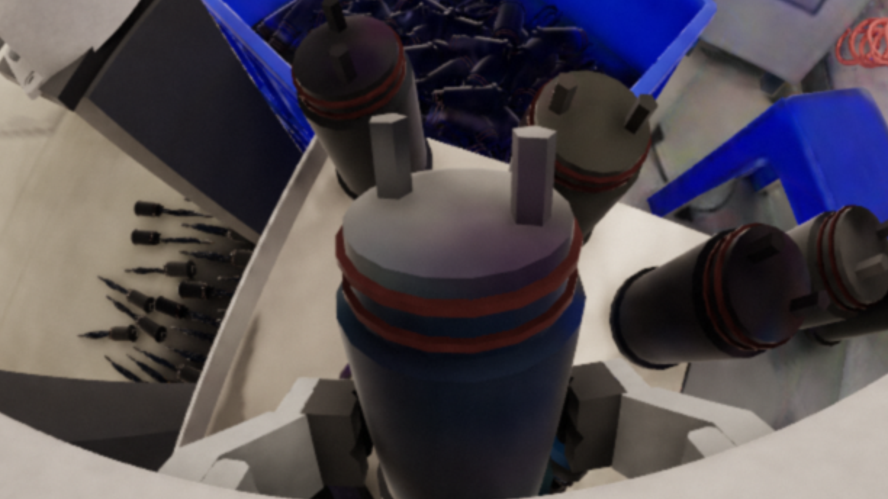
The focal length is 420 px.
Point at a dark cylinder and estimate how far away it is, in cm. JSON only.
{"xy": [460, 263], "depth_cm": 4.9}
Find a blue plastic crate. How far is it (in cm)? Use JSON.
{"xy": [652, 42], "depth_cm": 52.9}
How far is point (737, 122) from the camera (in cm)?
101.0
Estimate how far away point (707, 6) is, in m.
0.410
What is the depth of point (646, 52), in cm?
55.1
